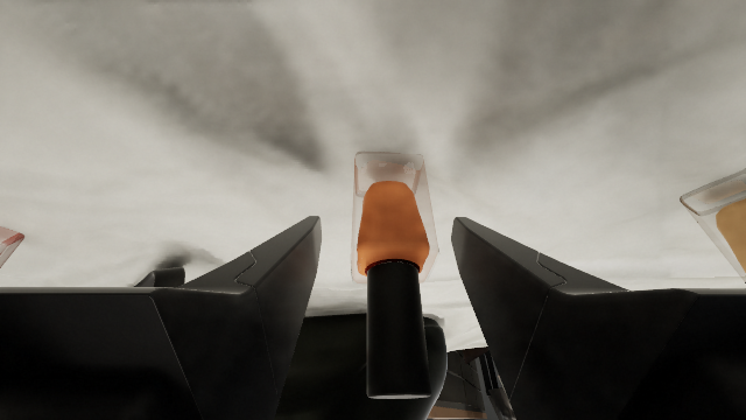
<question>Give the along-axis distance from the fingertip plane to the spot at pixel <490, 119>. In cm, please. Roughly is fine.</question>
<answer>Roughly 1 cm</answer>
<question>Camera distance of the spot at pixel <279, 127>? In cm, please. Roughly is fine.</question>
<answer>Roughly 10 cm</answer>
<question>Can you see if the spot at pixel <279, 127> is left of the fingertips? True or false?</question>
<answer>True</answer>
